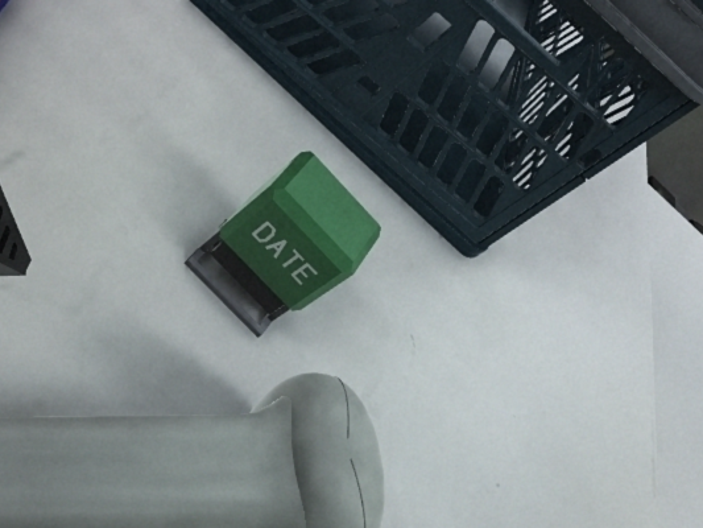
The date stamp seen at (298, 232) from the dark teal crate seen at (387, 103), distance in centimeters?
14.0 centimetres

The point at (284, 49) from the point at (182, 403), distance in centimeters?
19.1 centimetres

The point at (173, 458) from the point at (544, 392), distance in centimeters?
27.3 centimetres

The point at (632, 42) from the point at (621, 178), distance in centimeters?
29.2 centimetres

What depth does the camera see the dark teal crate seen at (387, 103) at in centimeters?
44.3 centimetres

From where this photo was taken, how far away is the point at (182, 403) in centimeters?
33.1 centimetres

